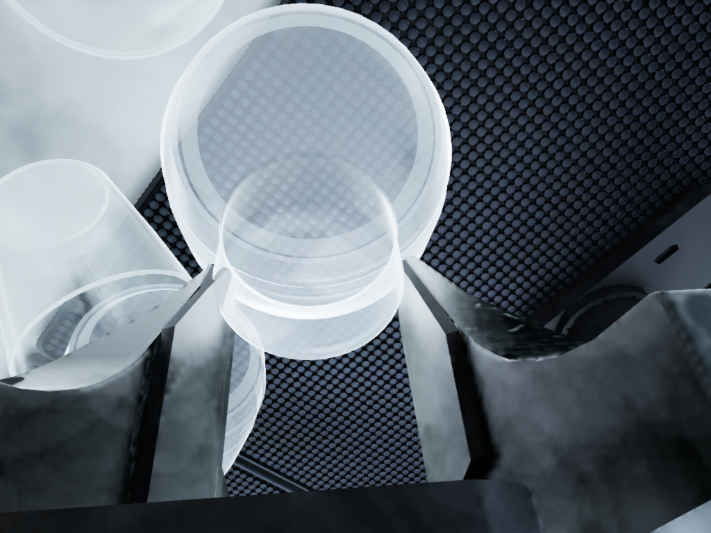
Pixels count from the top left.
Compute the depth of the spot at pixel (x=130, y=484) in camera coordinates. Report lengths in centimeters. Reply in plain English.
From the viewpoint of this photo, the spot at pixel (x=130, y=484) is 8.1 centimeters away.

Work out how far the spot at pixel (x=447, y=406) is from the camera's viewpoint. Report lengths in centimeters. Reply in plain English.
In this image, the depth of the spot at pixel (x=447, y=406) is roughly 9.7 centimeters.

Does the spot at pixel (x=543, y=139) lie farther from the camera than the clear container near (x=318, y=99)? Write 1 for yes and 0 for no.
1

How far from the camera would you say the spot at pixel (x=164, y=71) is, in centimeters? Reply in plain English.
The spot at pixel (x=164, y=71) sits 30.6 centimeters from the camera.

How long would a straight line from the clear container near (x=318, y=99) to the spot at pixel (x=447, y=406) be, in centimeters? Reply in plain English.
The segment joining the clear container near (x=318, y=99) and the spot at pixel (x=447, y=406) has a length of 8.3 centimeters.

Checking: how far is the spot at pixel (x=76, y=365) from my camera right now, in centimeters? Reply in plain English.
Measured from the camera, the spot at pixel (x=76, y=365) is 8.4 centimeters away.

